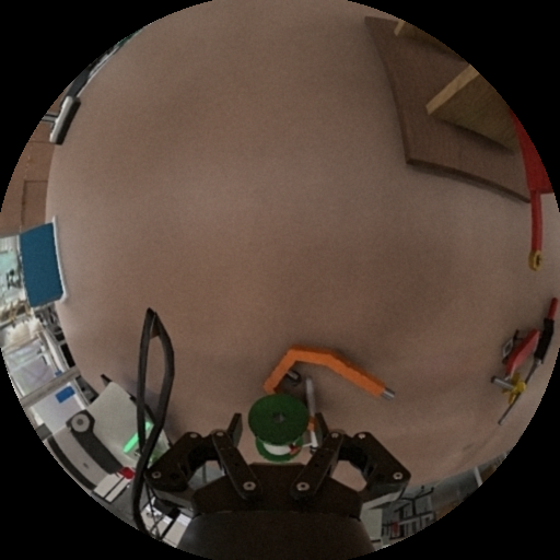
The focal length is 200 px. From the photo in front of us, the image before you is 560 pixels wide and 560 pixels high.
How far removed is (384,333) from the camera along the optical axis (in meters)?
0.15

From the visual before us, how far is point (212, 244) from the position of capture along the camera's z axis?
175mm

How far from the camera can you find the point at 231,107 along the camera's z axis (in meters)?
0.14

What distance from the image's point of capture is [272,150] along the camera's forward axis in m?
0.14

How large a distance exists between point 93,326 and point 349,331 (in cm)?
51.2

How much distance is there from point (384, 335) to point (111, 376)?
1.966ft

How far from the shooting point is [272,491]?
57 millimetres

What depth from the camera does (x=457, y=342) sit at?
133 mm

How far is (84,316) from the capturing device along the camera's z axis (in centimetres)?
31.3

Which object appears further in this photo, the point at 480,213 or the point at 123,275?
the point at 123,275

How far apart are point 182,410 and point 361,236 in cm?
36.8

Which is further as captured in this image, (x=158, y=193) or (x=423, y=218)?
(x=158, y=193)

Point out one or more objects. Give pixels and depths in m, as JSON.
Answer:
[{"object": "gantry", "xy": [288, 359], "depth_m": 0.166}, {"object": "drum", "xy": [283, 417], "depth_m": 0.153}]

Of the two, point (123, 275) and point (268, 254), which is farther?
point (123, 275)

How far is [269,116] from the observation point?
13.5cm

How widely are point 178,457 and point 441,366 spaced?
236 mm

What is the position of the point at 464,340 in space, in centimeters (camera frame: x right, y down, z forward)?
(18.4, 6.1, 13.1)

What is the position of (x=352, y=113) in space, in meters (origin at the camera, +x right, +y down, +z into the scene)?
(0.062, -0.141, 0.118)
